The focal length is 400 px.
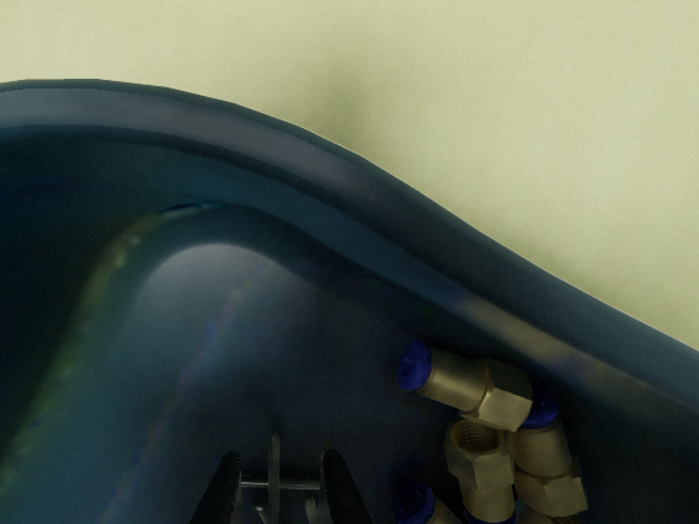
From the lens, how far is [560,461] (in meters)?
0.107

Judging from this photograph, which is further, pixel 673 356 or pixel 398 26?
pixel 398 26

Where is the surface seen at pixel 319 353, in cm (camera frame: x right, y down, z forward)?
(-1.0, 2.4, 10.6)

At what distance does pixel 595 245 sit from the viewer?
4.46 inches

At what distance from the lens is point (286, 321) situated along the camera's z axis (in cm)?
10.2

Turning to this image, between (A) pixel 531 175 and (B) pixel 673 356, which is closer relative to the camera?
(B) pixel 673 356

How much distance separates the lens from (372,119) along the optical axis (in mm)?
98

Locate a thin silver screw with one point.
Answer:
[273, 491]

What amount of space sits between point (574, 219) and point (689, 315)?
0.132 ft

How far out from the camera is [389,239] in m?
0.035

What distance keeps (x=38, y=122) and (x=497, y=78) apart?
9.7cm

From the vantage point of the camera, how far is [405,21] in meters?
0.095

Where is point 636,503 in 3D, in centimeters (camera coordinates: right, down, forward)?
(6.6, 5.8, 11.2)

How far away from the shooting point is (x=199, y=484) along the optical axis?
10.8 centimetres

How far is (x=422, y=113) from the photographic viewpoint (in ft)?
0.327

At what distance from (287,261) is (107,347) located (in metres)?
0.054
